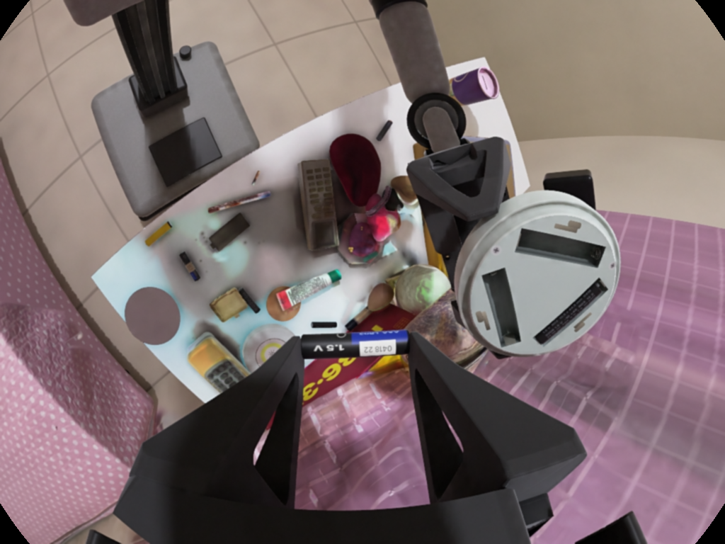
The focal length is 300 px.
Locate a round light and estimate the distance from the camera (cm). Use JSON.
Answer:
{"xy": [553, 264], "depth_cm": 11.5}

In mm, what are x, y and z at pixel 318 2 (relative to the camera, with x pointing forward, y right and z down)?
(981, -206, -1274)

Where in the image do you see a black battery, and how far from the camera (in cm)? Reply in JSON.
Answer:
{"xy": [591, 293], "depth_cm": 11.6}

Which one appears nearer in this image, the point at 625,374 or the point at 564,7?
the point at 625,374

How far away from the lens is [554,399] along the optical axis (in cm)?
27.2

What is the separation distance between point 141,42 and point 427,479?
0.723m

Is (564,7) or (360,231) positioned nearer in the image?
(360,231)

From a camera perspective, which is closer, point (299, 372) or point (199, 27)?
point (299, 372)

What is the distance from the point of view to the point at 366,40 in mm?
1143

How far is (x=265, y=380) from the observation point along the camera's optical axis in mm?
73

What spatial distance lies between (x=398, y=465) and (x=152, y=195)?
91.8 centimetres

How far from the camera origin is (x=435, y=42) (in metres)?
0.249

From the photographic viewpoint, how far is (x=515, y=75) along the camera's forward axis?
107.5 cm

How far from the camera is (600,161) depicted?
764 mm

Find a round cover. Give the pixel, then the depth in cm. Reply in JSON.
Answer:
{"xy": [154, 318], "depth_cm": 34.1}

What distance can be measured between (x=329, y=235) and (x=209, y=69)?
2.592 ft

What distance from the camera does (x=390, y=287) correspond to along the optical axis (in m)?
0.502

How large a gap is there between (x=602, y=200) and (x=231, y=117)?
3.691 feet

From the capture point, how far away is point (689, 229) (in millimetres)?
284

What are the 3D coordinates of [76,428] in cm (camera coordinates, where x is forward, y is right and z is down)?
(37.6, -65.1, 35.6)
